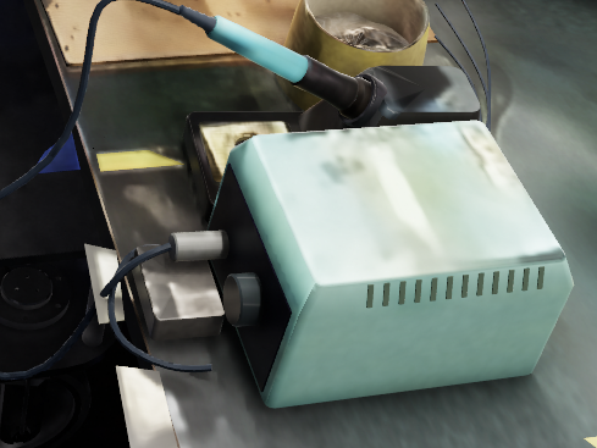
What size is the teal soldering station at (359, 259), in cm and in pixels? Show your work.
Actual size ≈ 18.5 cm
Endpoints: (217, 278), (552, 234)
Size in pixels = √((552 - 217)² + (278 - 234)²) = 338 px
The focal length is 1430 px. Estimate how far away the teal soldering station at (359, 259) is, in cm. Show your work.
Depth = focal length × actual size / size in pixels = 1430 × 18.5 / 338 = 78.3 cm
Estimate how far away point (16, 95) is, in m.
1.40
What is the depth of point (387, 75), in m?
0.88
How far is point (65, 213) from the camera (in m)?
1.29
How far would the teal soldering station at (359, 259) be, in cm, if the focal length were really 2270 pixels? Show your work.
Depth = focal length × actual size / size in pixels = 2270 × 18.5 / 338 = 124.2 cm
